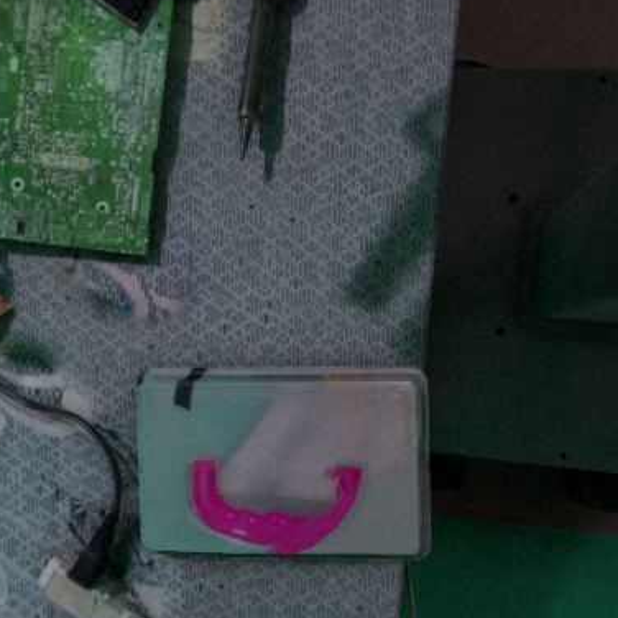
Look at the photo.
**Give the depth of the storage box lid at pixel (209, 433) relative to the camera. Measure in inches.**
~10.6 inches

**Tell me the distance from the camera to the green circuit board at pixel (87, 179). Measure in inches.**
~12.1 inches

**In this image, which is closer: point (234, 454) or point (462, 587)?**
Point (234, 454)

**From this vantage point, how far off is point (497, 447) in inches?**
~26.1 inches

